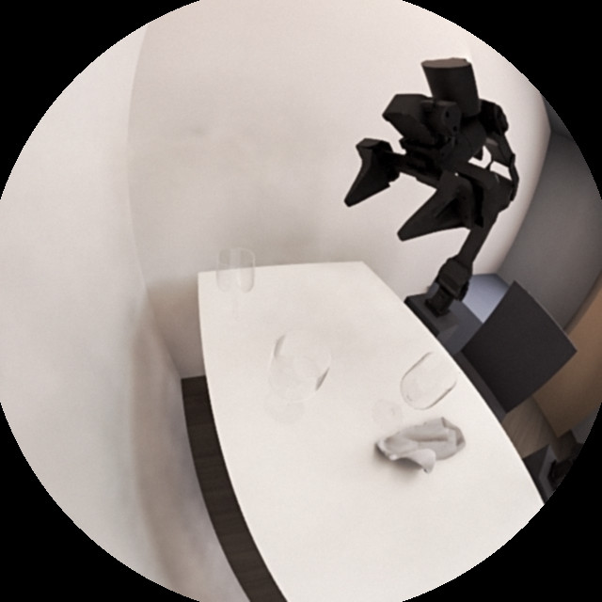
Which one is less deep in the scene, the grey cloth at pixel (x=432, y=448) or the point at (x=433, y=103)? -> point at (x=433, y=103)
Let me know the depth of the clear wine glass at pixel (x=302, y=356). Give it in millimetres. Leave out the unit. -> 238
Need depth of the point at (x=326, y=466) from the camera. Give it in millimetres. Leave out the unit. -> 215
